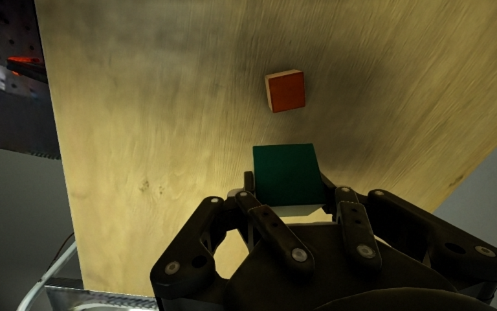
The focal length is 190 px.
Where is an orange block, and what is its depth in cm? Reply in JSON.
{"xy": [288, 89], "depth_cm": 20.9}
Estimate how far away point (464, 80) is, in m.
0.25
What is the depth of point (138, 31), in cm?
21.2
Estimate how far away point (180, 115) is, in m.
0.26
